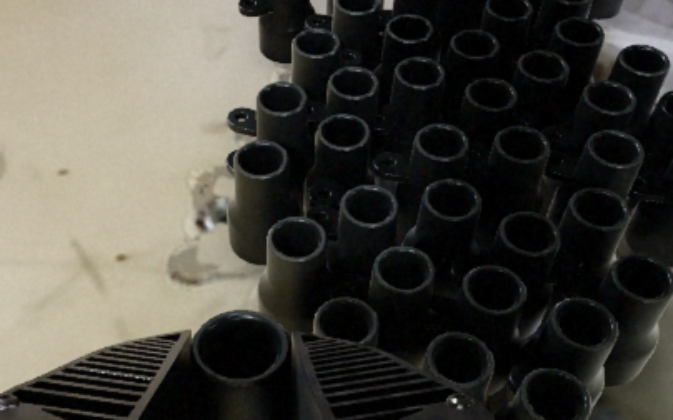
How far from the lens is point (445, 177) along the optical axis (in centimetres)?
27.8

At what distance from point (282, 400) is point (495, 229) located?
0.163m

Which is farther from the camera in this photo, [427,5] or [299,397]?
[427,5]

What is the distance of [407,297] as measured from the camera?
0.236 m

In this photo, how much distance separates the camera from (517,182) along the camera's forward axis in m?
0.279

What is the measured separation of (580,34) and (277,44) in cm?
12.5

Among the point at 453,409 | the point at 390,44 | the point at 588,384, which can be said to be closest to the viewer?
the point at 453,409

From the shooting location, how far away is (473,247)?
0.274 m

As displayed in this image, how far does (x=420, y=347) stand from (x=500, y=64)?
13.8cm

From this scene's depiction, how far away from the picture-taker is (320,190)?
281mm

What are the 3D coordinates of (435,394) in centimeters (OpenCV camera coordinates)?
(1.5, 2.7, 12.0)

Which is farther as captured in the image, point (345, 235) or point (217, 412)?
point (345, 235)

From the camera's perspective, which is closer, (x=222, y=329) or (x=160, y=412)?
(x=160, y=412)

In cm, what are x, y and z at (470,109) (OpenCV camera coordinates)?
(4.7, -3.5, 29.3)

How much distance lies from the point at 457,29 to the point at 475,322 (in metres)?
0.151

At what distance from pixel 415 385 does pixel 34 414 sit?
0.056 metres

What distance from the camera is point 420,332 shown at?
0.252 m

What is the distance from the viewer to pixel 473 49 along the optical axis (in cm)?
32.4

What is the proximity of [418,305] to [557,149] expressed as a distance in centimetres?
9.4

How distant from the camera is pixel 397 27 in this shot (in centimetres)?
32.5

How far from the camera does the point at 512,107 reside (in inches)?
11.47

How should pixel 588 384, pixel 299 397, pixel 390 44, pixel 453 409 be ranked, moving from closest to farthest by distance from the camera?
1. pixel 453 409
2. pixel 299 397
3. pixel 588 384
4. pixel 390 44

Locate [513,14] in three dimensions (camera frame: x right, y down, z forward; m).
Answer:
(0.071, -0.078, 0.339)
